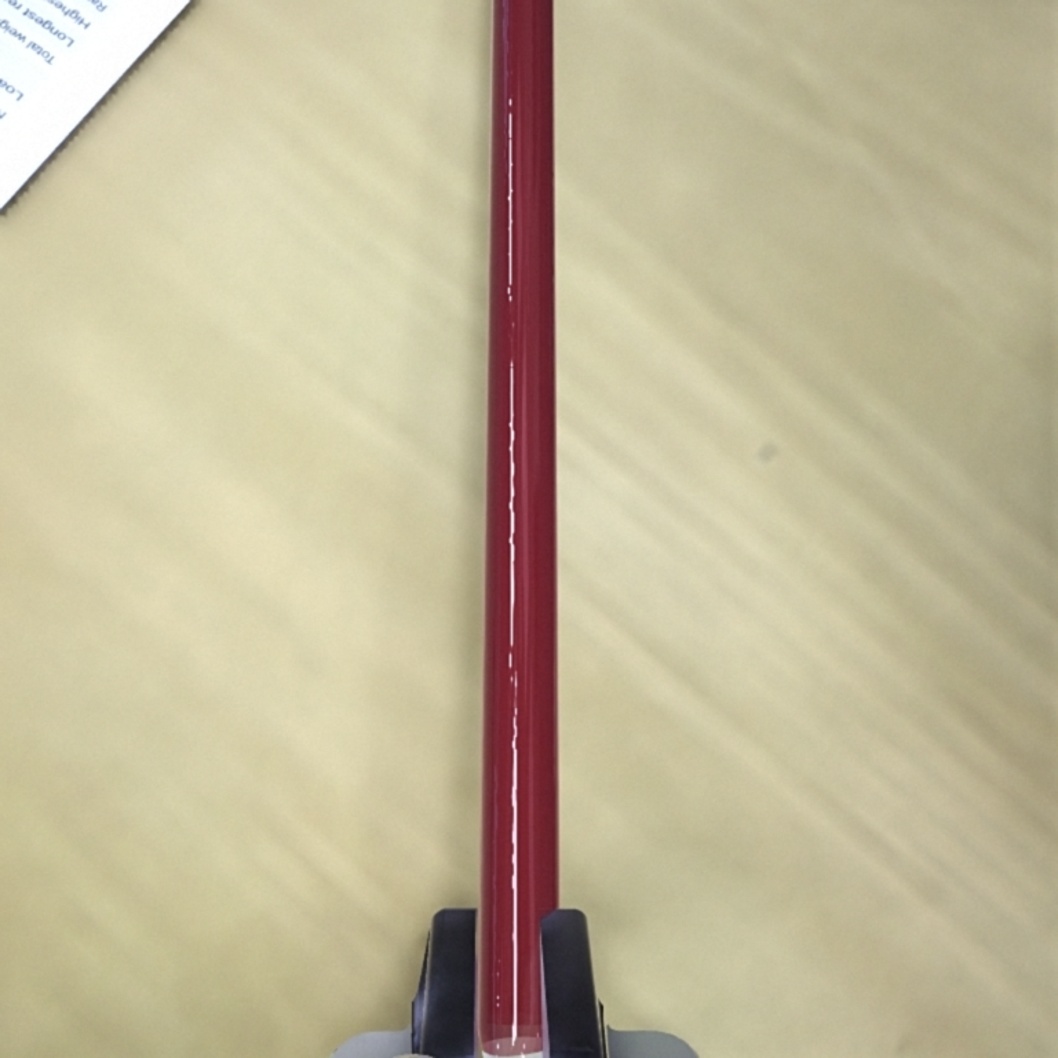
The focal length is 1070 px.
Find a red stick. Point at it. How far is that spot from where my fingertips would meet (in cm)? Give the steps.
Where the fingertips would meet: pixel (518, 968), depth ~ 16.6 cm
Red stick: pixel (513, 750), depth ~ 16.2 cm
Ahead = object depth - fingertip depth = 16.2 - 16.6 = -0.4 cm
Right of the fingertips ~ -0.1 cm
Down from the fingertips ~ -3.4 cm
Distance = sqrt(ahead**2 + right**2 + down**2) = sqrt((-0.4)**2 + (-0.1)**2 + (-3.4)**2) = 3.4 cm
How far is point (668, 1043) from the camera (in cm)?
13.5
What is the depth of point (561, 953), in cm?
14.9
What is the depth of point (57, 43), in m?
0.216
